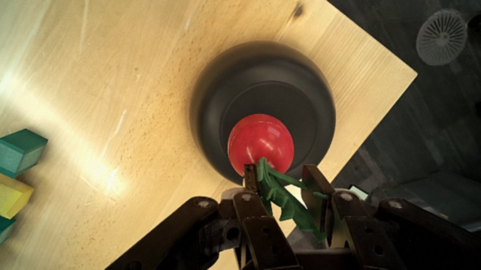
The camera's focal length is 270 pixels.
<question>Which way must you shift to be aligned with the green cube at (14,156): left or right?</question>
<answer>left</answer>
